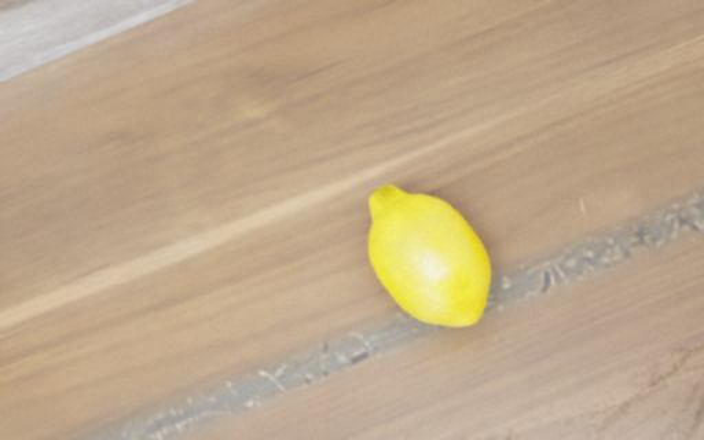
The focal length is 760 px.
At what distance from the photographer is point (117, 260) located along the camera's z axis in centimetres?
47.7

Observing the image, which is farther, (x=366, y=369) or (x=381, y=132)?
(x=381, y=132)

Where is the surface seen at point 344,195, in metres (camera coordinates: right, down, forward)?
(-0.005, -0.015, 0.465)

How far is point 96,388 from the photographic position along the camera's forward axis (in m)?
0.45

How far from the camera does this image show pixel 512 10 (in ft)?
1.60

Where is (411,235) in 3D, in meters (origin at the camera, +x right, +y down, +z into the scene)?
(0.030, 0.008, 0.388)

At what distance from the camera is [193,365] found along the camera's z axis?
44.7 cm

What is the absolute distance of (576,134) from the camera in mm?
453

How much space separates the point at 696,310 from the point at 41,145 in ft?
1.37

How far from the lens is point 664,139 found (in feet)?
1.45

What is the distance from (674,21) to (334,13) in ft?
0.70

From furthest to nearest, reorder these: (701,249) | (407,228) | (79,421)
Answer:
(79,421) > (701,249) > (407,228)

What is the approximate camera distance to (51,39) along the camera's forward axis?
522 mm

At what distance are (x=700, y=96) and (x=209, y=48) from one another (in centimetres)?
31.1

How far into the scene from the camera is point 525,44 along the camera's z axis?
47.8 cm

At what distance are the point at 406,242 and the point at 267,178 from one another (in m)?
0.13

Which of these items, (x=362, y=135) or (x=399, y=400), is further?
(x=362, y=135)
